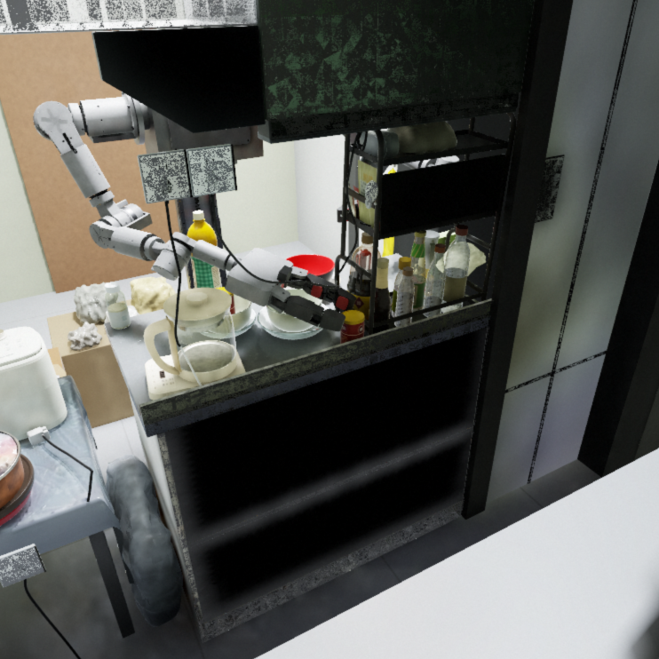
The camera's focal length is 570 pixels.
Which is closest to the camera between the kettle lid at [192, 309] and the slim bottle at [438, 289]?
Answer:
The kettle lid sits closer.
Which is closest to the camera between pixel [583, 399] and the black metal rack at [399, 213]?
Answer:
The black metal rack at [399, 213] sits closer.
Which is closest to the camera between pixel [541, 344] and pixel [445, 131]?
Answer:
Pixel [445, 131] sits closer.
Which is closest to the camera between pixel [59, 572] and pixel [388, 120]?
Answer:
Pixel [388, 120] sits closer.
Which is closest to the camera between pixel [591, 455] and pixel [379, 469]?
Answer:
Pixel [379, 469] sits closer.
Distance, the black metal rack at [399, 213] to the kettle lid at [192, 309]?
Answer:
Somewhere around 1.7 ft.
